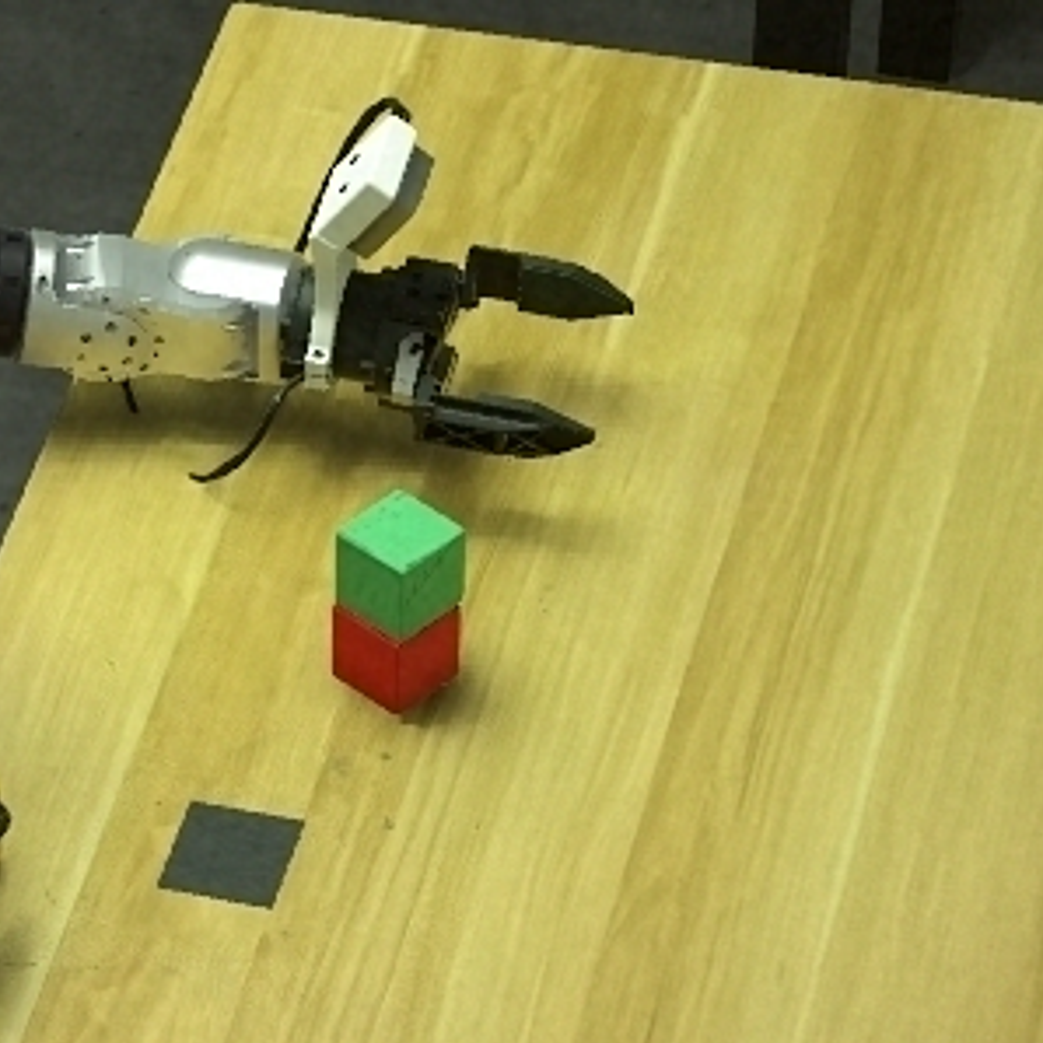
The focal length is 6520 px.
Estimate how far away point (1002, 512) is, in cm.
289.5
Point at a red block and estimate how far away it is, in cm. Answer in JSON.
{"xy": [355, 656], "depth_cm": 280.0}
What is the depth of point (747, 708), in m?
2.802
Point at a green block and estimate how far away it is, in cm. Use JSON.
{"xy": [376, 561], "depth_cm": 275.7}
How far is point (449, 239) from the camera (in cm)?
304.8
